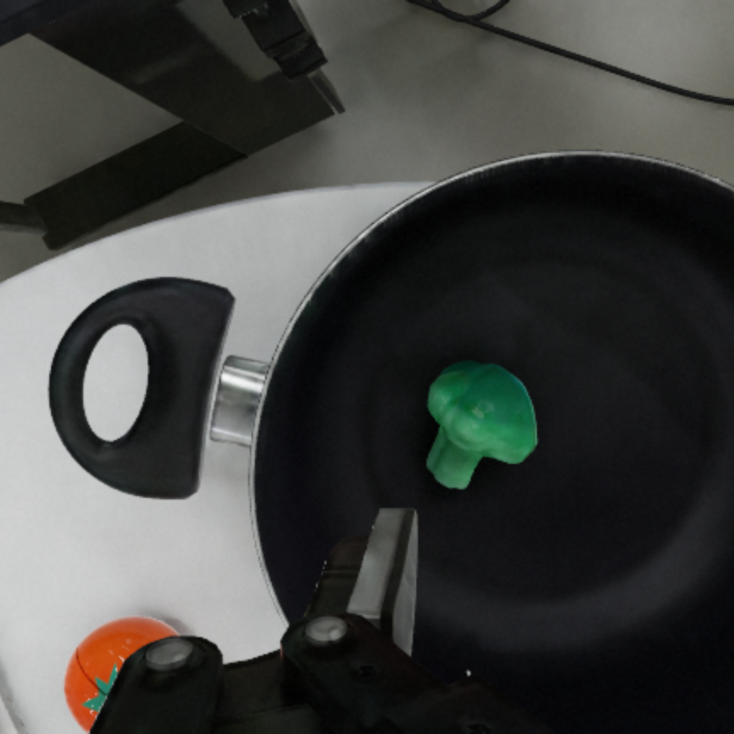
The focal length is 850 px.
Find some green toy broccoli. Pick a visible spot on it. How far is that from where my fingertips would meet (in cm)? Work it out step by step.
Where the fingertips would meet: at (641, 528), depth ≈ 16.6 cm
Green toy broccoli: at (481, 413), depth ≈ 36.4 cm
Forward = object depth − fingertip depth = 36.4 − 16.6 = 19.8 cm
Right of the fingertips ≈ -2.7 cm
Down from the fingertips ≈ -1.2 cm
Distance = √(forward² + right² + down²) = √(19.8² + (-2.7)² + (-1.2)²) = 20.0 cm
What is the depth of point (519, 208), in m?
0.39
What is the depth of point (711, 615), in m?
0.41
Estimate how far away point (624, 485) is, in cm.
42.2
